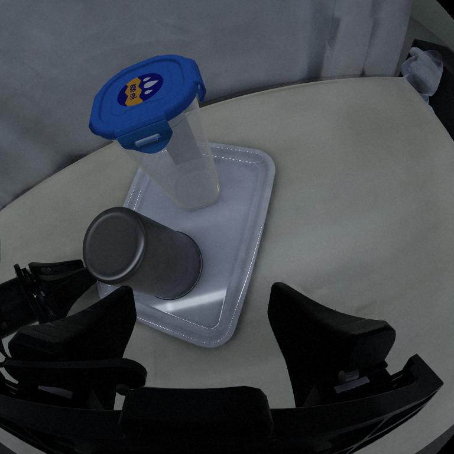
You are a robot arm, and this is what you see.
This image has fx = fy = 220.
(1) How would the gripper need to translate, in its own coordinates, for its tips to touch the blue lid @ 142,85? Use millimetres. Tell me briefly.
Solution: Move 42 mm left, 132 mm up and 54 mm forward.
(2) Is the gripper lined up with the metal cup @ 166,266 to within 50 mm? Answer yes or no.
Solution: Yes.
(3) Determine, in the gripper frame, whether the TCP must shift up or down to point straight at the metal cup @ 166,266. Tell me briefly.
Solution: Go down.
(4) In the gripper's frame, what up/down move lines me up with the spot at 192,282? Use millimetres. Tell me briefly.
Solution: Move 57 mm down.
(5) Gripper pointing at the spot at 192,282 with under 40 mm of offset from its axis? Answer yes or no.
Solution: No.
